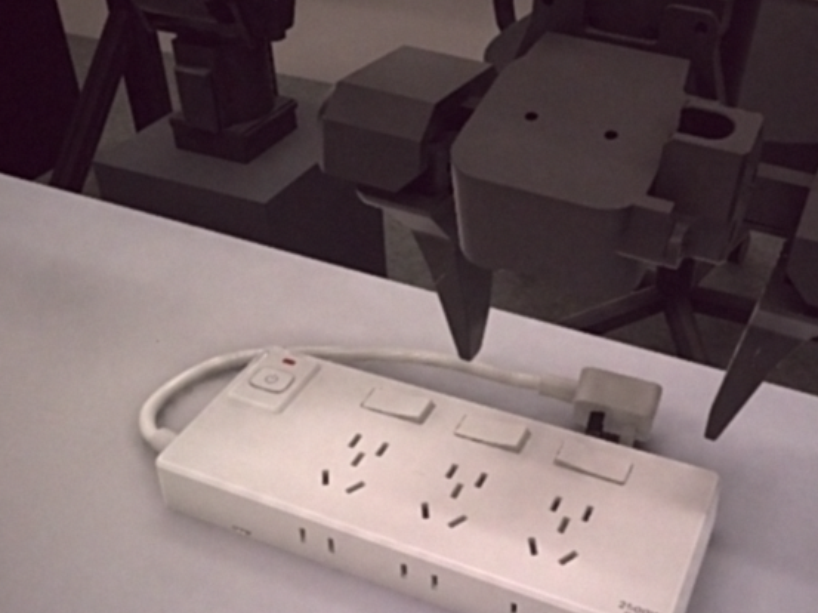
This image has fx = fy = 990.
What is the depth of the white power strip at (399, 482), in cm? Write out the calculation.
Actual size ≈ 21.1 cm
Endpoints: (198, 415), (695, 581)
Size in pixels = sqrt((695 - 198)^2 + (581 - 415)^2) = 524 px
Distance = focal length * actual size / size in pixels = 990 * 21.1 / 524 = 39.9 cm
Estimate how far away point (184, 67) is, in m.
0.627
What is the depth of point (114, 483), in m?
0.420
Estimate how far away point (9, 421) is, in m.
0.452
